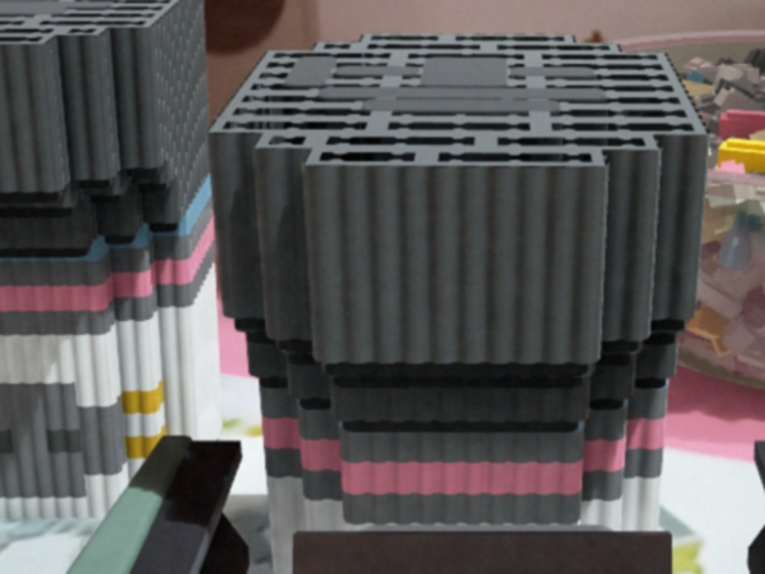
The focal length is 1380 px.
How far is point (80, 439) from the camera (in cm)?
27.0
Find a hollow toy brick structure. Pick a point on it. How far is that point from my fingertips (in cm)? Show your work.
Where the fingertips would meet: at (498, 457), depth ~ 22.3 cm
Hollow toy brick structure: at (460, 360), depth ~ 16.8 cm
Ahead = object depth - fingertip depth = 16.8 - 22.3 = -5.5 cm
Right of the fingertips ~ -0.4 cm
Down from the fingertips ~ -2.2 cm
Distance = sqrt(ahead**2 + right**2 + down**2) = sqrt((-5.5)**2 + (-0.4)**2 + (-2.2)**2) = 5.9 cm
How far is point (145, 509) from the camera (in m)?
0.186
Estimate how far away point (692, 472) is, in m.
0.297
